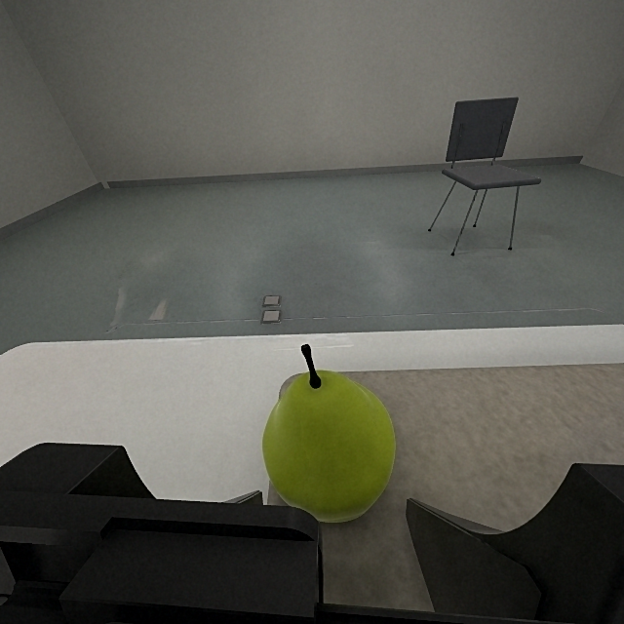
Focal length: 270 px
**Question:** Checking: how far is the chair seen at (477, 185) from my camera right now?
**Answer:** 162.0 centimetres.

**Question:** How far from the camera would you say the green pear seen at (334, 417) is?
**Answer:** 11.4 centimetres.

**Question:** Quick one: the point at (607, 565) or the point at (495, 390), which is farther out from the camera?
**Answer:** The point at (495, 390).

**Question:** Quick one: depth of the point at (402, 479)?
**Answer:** 15.6 centimetres.

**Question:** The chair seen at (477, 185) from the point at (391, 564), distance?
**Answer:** 198.7 centimetres.

